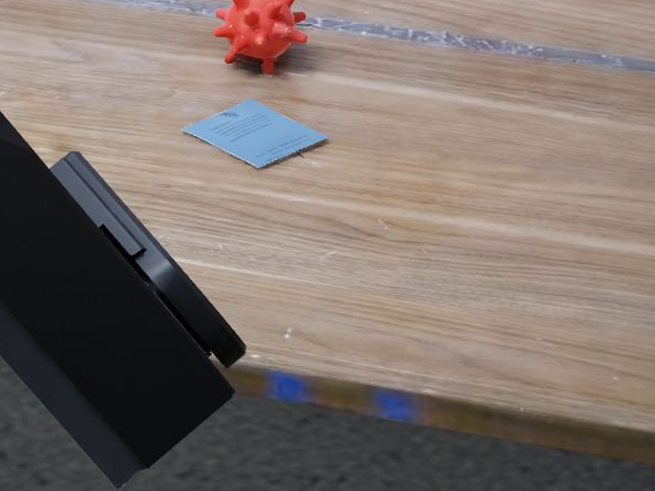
<question>Quick one: depth of the spot at (354, 201)? Round it.</question>
<answer>10 feet</answer>
<question>Who's farther from the camera here, the spot at (495, 469) or the light blue rectangle at pixel (229, 128)?</question>
<answer>the spot at (495, 469)</answer>
<question>How far does the camera sit from the red spiky ball at pixel (257, 37)? Round it.</question>
<answer>10 feet</answer>
